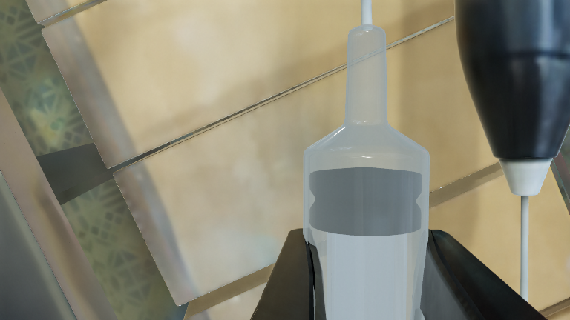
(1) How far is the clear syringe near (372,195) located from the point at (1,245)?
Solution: 0.113m
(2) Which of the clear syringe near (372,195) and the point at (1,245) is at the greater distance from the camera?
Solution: the point at (1,245)
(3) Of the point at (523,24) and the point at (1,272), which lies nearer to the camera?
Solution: the point at (523,24)
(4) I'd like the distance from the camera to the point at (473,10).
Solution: 0.137m
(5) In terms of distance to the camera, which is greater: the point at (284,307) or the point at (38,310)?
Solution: the point at (38,310)
